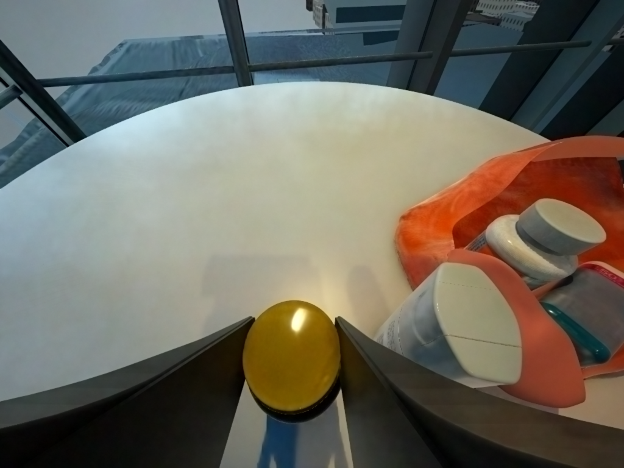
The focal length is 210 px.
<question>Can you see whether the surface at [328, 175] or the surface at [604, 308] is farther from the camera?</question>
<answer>the surface at [328, 175]</answer>
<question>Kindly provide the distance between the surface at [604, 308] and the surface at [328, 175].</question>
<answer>about 28.3 cm</answer>
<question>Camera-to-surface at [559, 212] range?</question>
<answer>about 14.1 cm</answer>
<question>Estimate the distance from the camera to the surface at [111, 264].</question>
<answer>about 23.4 cm</answer>
